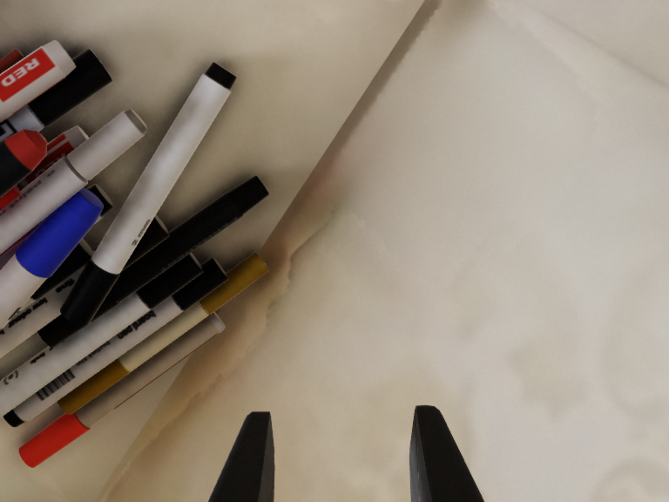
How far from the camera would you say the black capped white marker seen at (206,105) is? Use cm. approximately 34.8 cm
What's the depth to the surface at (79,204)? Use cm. approximately 32.9 cm
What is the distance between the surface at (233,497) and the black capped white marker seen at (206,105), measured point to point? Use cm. approximately 27.2 cm
